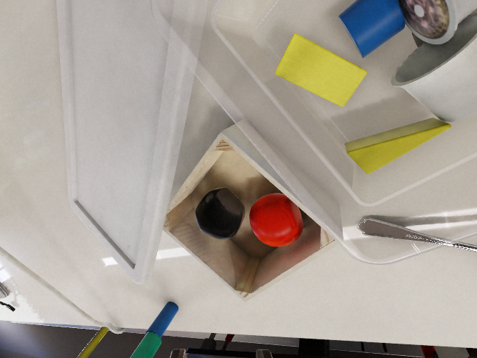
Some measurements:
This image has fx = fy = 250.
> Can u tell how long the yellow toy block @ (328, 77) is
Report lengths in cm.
around 6.6cm
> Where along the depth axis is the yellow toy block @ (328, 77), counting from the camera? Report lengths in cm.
around 19.6cm
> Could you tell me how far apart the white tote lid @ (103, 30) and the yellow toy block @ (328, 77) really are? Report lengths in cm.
around 20.7cm
